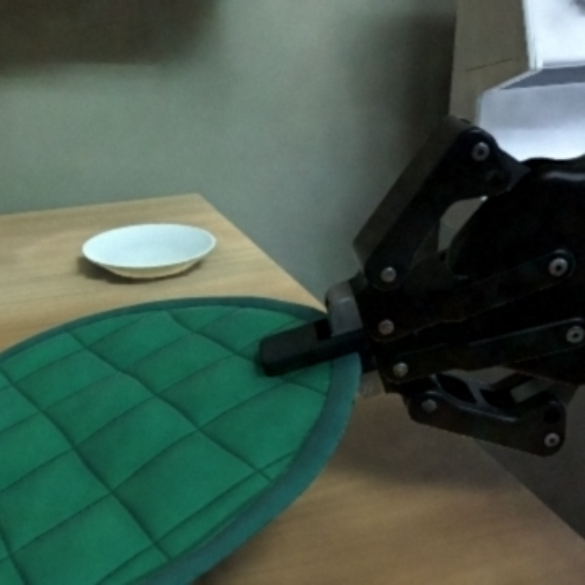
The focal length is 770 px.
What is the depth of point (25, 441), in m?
0.283
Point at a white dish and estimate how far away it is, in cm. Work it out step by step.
Location: (150, 254)
Opposite edges: (83, 251), (210, 251)
Size in pixels = 210 − 83 = 127 px
Physical size ≈ 8.9 cm
Depth = focal length × physical size ÷ size in pixels = 770 × 8.9 ÷ 127 = 54.0 cm
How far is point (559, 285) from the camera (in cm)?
25.7
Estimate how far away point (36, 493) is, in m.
0.255
